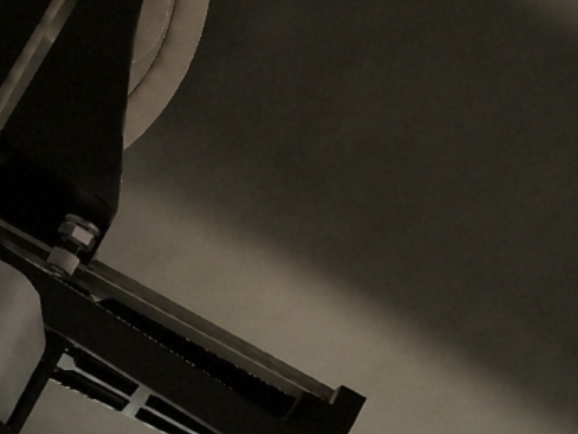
1. What's the distance to pixel <275, 276> from the camera position?
roughly 747mm
2. What's the distance to pixel <107, 61> from the camera position?
roughly 607mm
3. What's the distance to pixel <300, 130> from the camera position?
roughly 747mm
4. What's the distance to pixel <138, 277> from the camera position?
roughly 746mm
5. What's the distance to pixel <493, 73> from the camera position?
roughly 749mm
6. What's the distance to pixel <320, 295> from the camera position?
roughly 747mm
